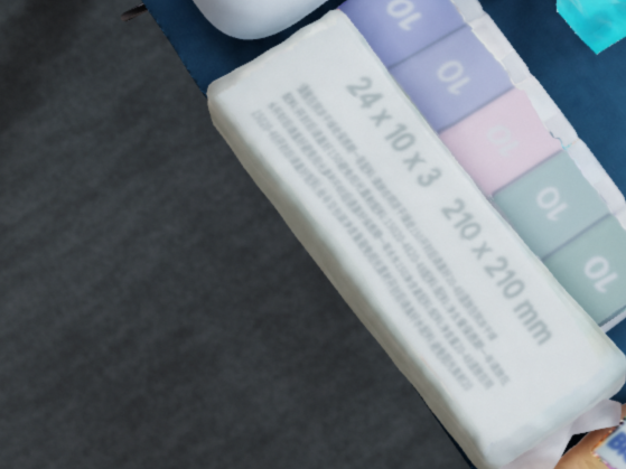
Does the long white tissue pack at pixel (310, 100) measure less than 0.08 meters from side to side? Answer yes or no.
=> no
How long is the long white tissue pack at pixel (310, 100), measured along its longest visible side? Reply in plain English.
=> The real-world length of the long white tissue pack at pixel (310, 100) comes to approximately 0.32 meters.
